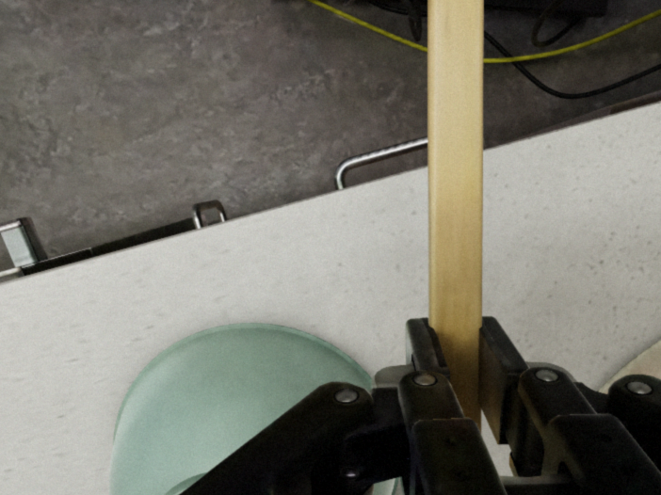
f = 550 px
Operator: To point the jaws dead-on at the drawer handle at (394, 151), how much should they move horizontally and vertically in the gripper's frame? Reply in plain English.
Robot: It's 0.004 m to the right and 0.029 m up in the gripper's frame.
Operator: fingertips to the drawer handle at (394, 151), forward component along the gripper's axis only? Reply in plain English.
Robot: 0.246 m.
